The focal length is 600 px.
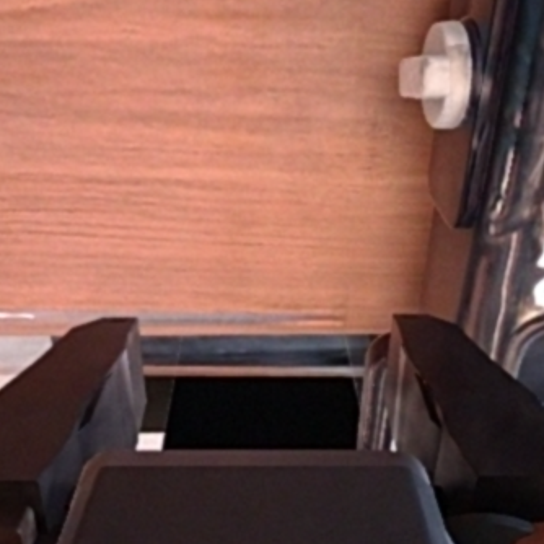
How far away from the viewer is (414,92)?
0.484 feet

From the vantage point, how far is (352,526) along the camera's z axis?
0.043 metres

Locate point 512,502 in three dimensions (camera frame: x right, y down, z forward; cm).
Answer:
(3.0, 2.9, 7.7)

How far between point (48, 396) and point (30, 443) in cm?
1.0

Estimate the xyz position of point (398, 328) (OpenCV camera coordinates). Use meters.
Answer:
(0.024, 0.010, 0.112)

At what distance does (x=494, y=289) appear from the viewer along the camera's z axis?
0.160 meters

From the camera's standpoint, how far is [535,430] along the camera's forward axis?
83 millimetres

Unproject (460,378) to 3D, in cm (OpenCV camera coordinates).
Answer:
(3.0, 1.6, 9.4)

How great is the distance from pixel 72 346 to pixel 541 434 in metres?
0.077

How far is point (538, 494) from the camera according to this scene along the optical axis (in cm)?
7.6

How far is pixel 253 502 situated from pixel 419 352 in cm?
6.4

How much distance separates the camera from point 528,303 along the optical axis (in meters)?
0.161

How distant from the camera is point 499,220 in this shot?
0.493ft

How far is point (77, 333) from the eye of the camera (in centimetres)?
11.1

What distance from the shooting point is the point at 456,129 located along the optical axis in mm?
157

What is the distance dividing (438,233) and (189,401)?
1.272 ft
